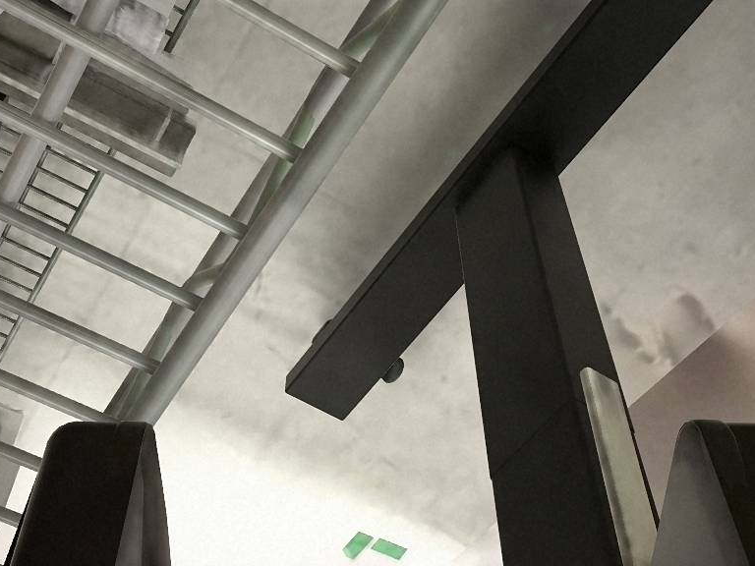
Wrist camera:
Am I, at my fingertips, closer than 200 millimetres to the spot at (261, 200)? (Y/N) Y
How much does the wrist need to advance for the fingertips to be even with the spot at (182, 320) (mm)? 135 millimetres
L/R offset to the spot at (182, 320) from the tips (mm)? 43 millimetres left
